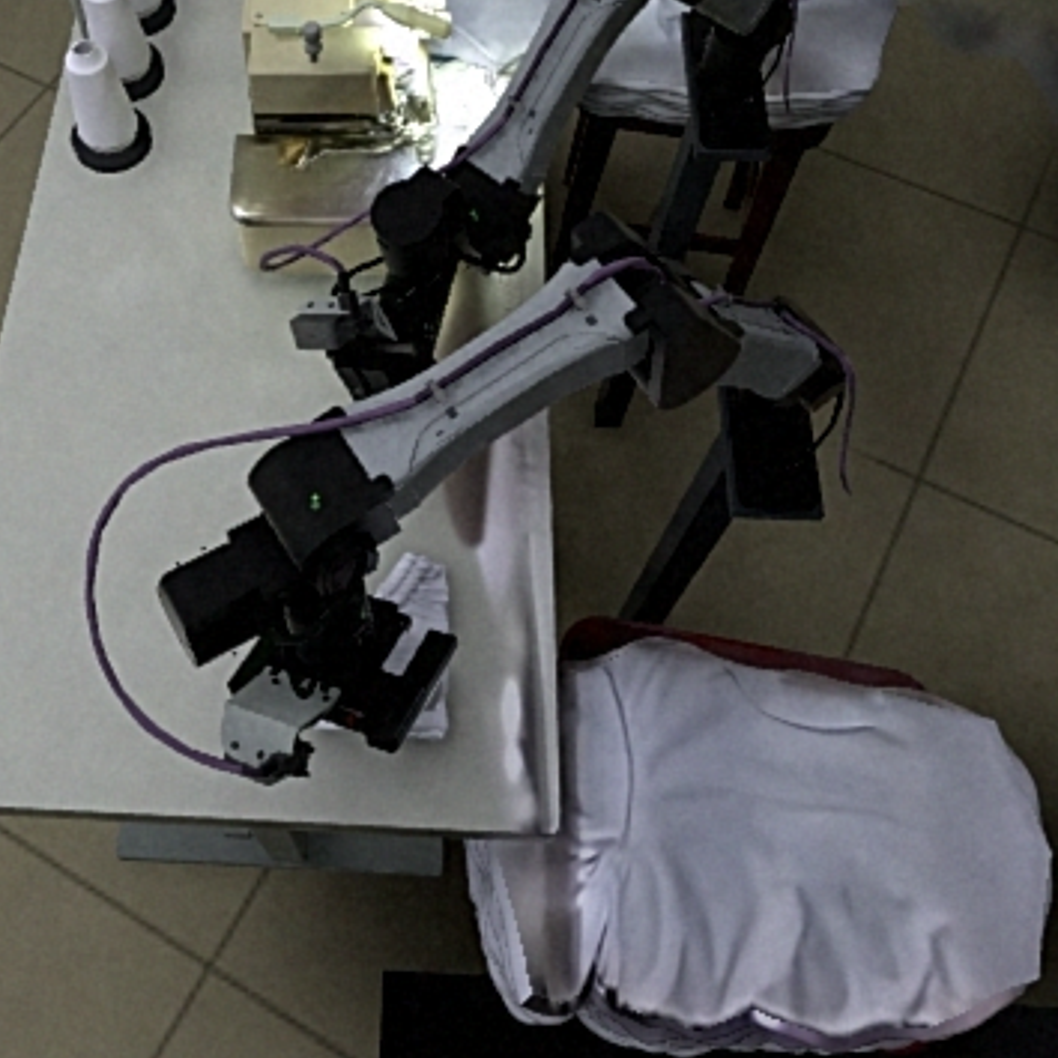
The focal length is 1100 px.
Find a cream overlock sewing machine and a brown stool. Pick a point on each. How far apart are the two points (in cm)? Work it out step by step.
Cream overlock sewing machine: pixel (321, 58), depth ≈ 96.0 cm
Brown stool: pixel (766, 180), depth ≈ 164.1 cm
Difference in the image plane ≈ 64.1 cm
Depth difference = 164.1 − 96.0 = 68.1 cm
Straight-line distance = √(difference in the image plane² + depth difference²) = √(64.1² + 68.1²) = 93.5 cm
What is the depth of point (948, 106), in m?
2.163
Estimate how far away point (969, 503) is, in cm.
178.6
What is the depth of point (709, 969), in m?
0.868
